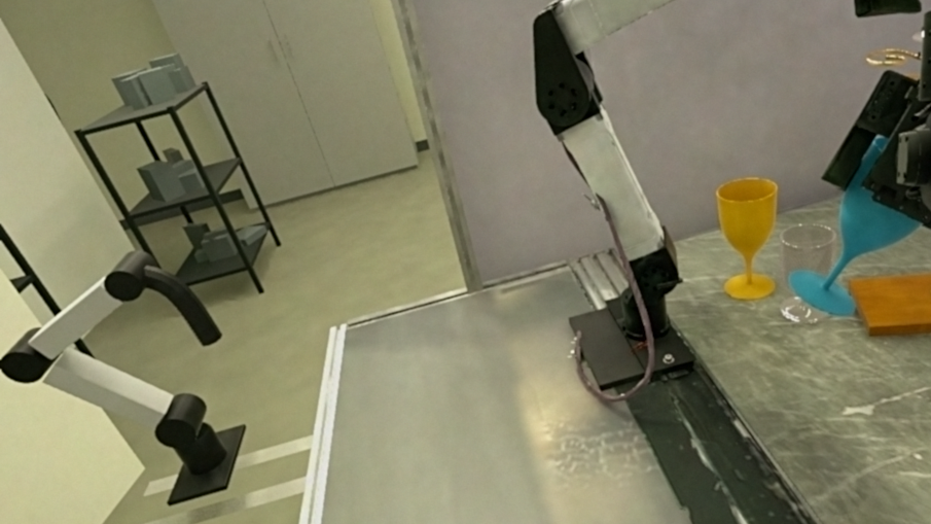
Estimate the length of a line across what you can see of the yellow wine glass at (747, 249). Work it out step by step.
True size ≈ 18.4 cm
Endpoints: (747, 178), (747, 299)
Size in the image = 299 − 178 = 121 px
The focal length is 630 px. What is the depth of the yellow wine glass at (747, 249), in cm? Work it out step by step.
Depth = focal length × true size ÷ size in the image = 630 × 18.4 ÷ 121 = 95.8 cm
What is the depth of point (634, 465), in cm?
72.7
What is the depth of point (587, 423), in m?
0.802
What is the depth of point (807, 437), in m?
0.715
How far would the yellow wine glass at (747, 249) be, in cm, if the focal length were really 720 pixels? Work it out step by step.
Depth = focal length × true size ÷ size in the image = 720 × 18.4 ÷ 121 = 109.5 cm
